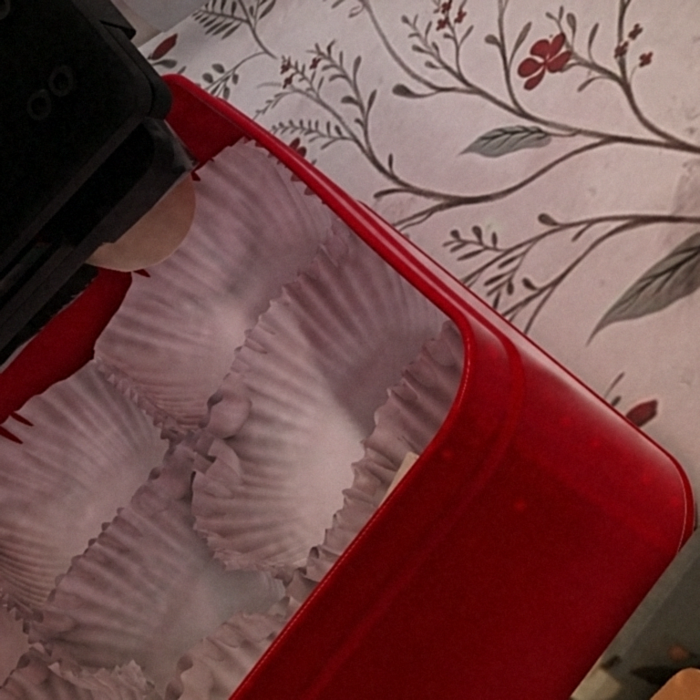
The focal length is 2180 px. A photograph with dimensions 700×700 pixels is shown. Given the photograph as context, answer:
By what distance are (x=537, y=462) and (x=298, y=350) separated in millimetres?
128

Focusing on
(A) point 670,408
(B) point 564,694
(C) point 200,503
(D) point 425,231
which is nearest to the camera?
(B) point 564,694

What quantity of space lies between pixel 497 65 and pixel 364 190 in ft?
0.15

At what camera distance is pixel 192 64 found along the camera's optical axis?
2.067 feet

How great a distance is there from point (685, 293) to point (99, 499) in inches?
6.93

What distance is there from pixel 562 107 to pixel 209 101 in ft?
0.26

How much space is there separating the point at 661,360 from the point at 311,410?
0.310ft

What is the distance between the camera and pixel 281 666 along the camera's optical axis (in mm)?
363

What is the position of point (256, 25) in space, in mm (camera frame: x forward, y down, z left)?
(613, -91, 26)

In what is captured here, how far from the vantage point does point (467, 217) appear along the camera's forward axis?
0.49 m

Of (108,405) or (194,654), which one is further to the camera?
(108,405)

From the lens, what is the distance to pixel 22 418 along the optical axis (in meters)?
0.53

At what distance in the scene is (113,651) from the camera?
0.49 m

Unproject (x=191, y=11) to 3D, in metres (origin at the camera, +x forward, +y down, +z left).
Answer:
(0.629, -0.098, 0.046)

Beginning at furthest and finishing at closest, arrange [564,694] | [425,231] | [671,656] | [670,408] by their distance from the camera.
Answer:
[425,231], [670,408], [564,694], [671,656]

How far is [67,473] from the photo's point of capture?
541 millimetres

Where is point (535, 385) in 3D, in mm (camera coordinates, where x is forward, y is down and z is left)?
(372, 6, -32)

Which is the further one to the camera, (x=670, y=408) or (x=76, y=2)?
(x=670, y=408)

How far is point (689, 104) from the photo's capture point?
45.5 cm

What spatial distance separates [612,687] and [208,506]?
0.426 ft

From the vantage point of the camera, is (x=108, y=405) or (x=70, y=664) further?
(x=108, y=405)

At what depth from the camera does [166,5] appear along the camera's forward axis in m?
0.63

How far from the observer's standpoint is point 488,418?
14.26 inches
